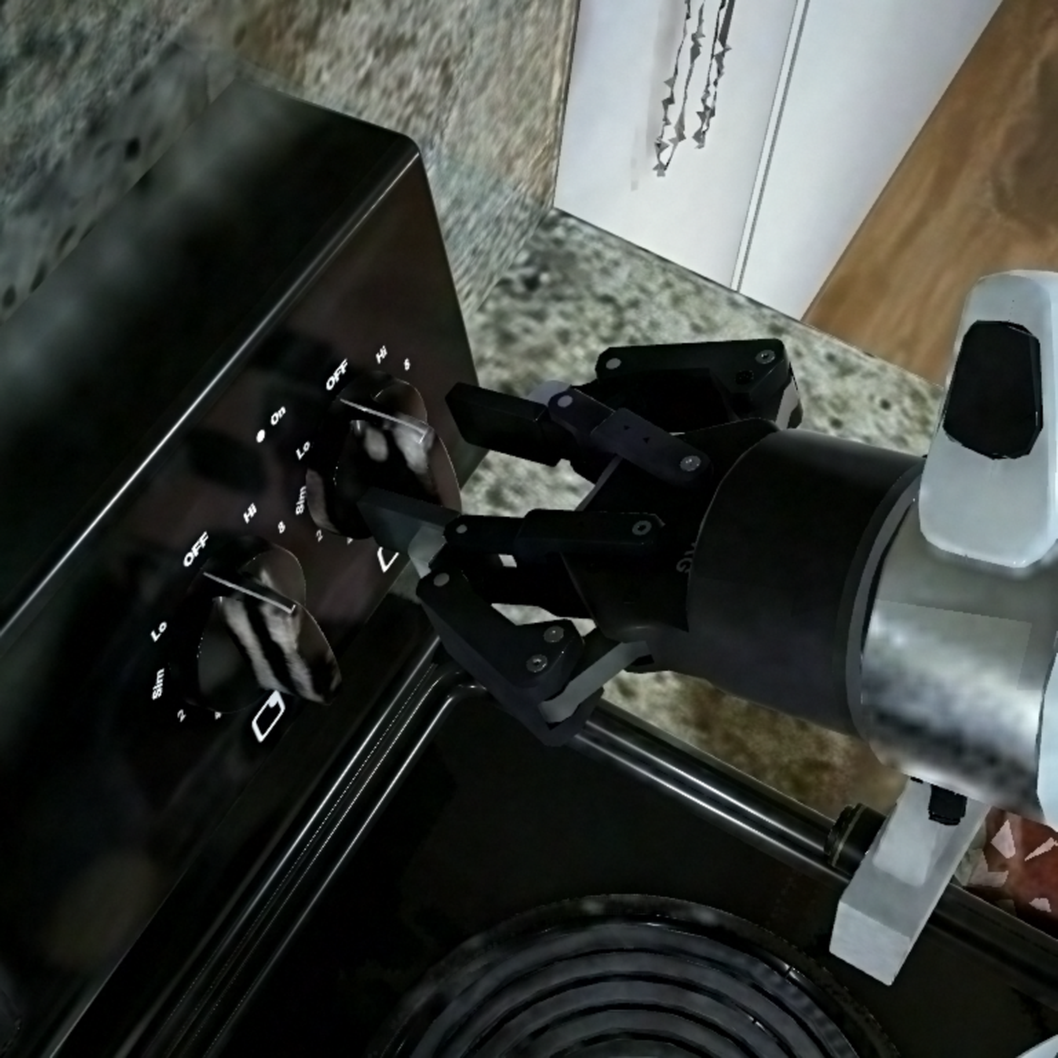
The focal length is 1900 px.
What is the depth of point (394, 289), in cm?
59.3
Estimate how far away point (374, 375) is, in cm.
59.2
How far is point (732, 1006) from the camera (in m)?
0.760
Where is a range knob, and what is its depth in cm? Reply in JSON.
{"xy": [226, 642], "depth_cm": 54.8}
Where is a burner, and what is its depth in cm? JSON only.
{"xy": [511, 1035], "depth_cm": 71.2}
